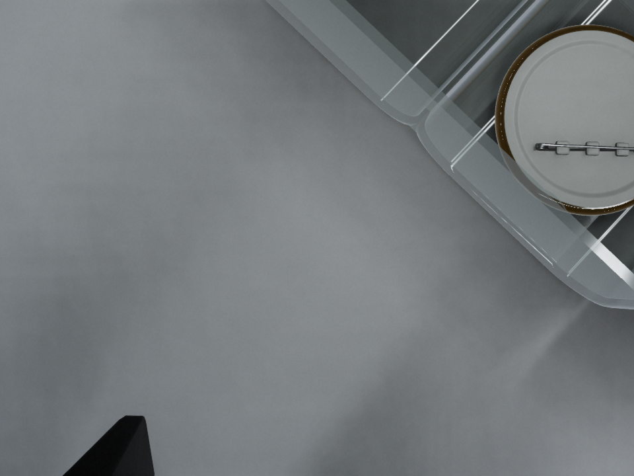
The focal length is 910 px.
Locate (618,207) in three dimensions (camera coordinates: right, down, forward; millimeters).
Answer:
(70, -7, 209)

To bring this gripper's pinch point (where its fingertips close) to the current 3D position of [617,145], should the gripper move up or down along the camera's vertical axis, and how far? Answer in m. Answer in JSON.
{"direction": "up", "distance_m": 0.050}

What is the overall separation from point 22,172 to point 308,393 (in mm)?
84

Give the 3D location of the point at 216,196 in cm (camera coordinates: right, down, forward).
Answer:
(-2.4, -1.0, 21.6)

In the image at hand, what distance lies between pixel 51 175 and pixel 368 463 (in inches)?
3.94

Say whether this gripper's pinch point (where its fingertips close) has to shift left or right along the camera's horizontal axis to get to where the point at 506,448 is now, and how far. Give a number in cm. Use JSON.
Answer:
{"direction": "right", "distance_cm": 3.0}

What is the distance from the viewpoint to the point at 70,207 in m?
0.215

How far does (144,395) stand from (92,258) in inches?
1.34

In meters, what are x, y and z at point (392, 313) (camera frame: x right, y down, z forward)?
(0.018, 0.018, 0.215)

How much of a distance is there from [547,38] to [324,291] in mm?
78

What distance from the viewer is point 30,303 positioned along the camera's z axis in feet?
0.700

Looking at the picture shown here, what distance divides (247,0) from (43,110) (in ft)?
0.179

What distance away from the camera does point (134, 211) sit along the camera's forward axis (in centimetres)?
21.5

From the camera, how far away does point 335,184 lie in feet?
0.711

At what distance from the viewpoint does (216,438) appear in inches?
8.37

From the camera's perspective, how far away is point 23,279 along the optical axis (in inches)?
8.42

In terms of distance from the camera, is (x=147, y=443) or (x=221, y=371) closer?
(x=147, y=443)

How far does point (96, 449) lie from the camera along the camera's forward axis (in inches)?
4.54

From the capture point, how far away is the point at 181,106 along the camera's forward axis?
0.217m

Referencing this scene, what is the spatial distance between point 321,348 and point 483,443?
0.145 ft

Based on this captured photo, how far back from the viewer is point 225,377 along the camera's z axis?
8.40 inches

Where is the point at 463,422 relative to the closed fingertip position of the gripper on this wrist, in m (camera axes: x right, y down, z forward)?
(0.020, 0.014, 0.086)

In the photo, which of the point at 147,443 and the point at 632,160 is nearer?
the point at 147,443

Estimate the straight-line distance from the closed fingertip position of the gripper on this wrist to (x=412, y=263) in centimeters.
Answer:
9.1
